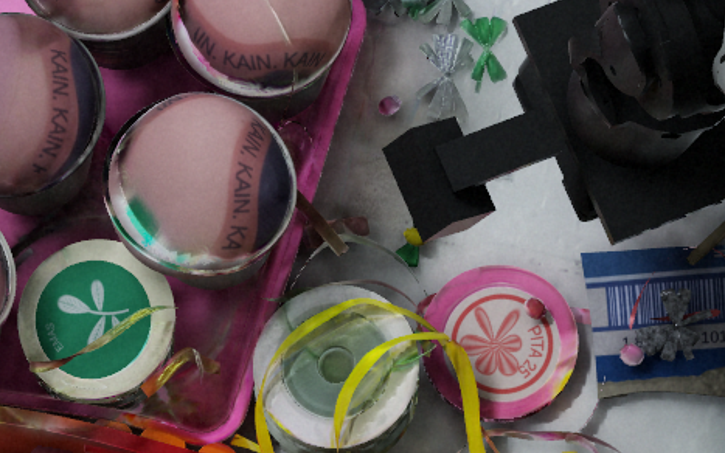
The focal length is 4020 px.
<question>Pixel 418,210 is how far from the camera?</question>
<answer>~1.62 m.</answer>
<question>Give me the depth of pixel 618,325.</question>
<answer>~1.74 m.</answer>
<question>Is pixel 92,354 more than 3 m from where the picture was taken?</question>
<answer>No.</answer>
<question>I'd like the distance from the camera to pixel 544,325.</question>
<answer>~1.74 m.</answer>
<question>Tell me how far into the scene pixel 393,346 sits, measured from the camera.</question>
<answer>~1.71 m.</answer>
